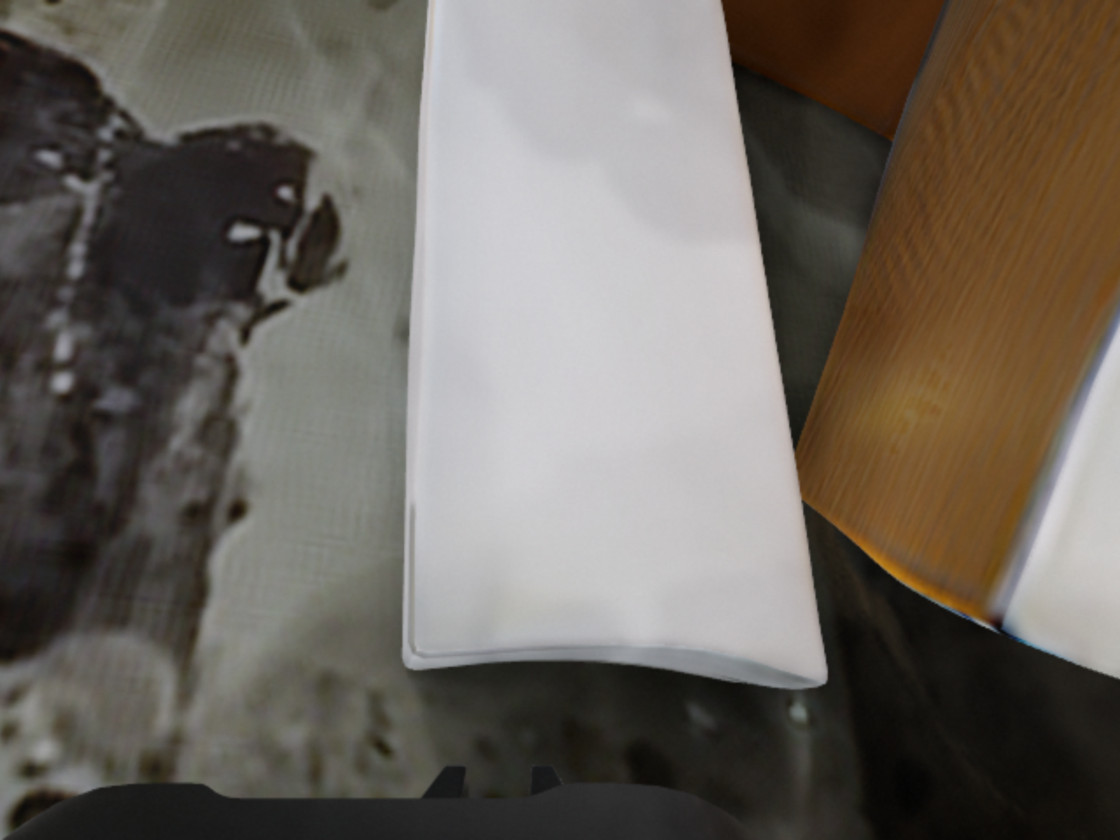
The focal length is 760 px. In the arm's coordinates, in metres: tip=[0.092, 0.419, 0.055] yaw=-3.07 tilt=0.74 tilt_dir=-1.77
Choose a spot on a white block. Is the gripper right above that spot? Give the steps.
White block: at (597, 485)
Going straight down, the gripper lands at: (468, 781)
Gap right in the image ≈ 0.019 m
Gap up in the image ≈ 0.060 m
Image right, in the arm's axes = (cos(yaw), sin(yaw)) = (cos(-3.07), sin(-3.07)) = (-0.997, -0.072)
Image up, in the arm's axes = (-sin(yaw), cos(yaw)) = (0.072, -0.997)
Move = gap right × image right + gap up × image up = 0.019 × (-0.997, -0.072) + 0.060 × (0.072, -0.997) = (-0.015, -0.061) m
Target = tip + move = (0.092, 0.419) + (-0.015, -0.061) = (0.077, 0.358) m
Distance to move = √((-0.015)² + (-0.061)²) = 0.063 m
Lined up (within 0.02 m)? 0.063 ≥ 0.02, so no
